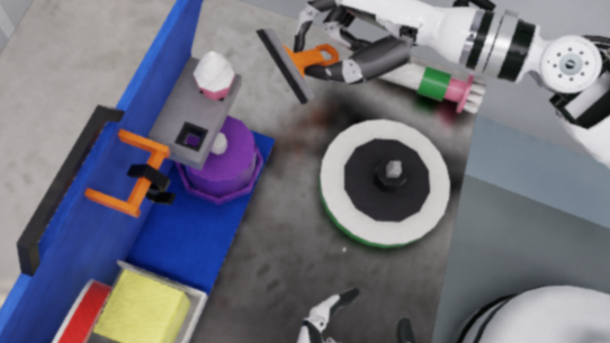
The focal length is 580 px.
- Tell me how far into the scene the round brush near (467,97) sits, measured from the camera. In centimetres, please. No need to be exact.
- About 64 cm
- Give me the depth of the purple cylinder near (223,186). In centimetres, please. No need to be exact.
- About 58 cm
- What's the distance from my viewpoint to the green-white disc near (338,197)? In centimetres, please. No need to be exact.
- About 61 cm
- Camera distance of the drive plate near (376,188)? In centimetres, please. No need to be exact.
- About 61 cm
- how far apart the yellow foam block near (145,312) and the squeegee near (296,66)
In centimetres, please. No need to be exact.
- About 26 cm
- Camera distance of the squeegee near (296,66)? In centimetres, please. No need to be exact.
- About 55 cm
